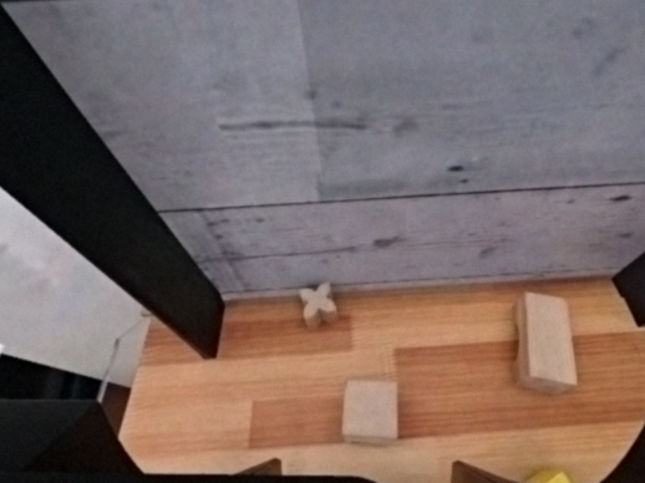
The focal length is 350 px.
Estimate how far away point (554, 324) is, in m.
0.25
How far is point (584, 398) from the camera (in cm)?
24.8
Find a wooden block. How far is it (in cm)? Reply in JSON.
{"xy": [550, 351], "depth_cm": 23.7}
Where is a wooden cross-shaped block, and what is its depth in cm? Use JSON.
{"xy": [320, 310], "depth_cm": 26.7}
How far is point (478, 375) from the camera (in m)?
0.26
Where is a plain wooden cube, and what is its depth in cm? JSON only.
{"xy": [365, 403], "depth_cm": 19.6}
